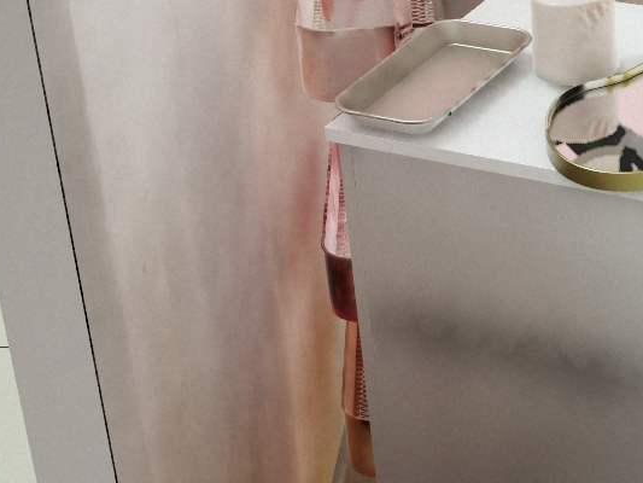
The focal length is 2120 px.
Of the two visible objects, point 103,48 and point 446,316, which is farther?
point 446,316

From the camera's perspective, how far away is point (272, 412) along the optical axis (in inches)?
101.32

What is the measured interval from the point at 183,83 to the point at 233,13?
267 millimetres

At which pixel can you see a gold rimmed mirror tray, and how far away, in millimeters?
[609,144], 1899 millimeters

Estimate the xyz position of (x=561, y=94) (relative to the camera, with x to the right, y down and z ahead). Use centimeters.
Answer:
(22.5, -13.7, 197.9)

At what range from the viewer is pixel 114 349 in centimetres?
187.6

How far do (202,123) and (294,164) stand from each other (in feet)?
1.747

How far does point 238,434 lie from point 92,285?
60.3 cm

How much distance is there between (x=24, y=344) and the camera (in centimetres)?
182.0

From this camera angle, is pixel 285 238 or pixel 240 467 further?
pixel 285 238

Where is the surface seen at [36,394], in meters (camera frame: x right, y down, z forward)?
(-0.248, 0.133, 1.844)

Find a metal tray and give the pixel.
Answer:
(448,81)

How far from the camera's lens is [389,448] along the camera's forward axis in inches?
85.74

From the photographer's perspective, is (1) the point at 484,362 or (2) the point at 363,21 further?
(2) the point at 363,21

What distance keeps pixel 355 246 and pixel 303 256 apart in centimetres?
73.8

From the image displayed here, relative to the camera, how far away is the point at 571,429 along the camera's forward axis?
79.85 inches

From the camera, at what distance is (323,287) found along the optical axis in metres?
2.958

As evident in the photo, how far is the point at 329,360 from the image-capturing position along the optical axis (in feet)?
9.823

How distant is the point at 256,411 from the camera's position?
2481mm
